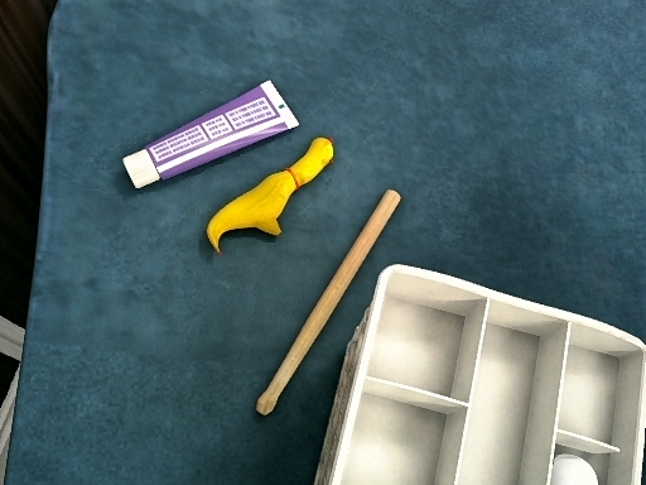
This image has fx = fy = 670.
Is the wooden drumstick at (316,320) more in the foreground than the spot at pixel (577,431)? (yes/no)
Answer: no
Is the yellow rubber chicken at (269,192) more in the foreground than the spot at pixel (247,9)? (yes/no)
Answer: yes
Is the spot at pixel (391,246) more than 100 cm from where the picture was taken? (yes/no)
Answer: no
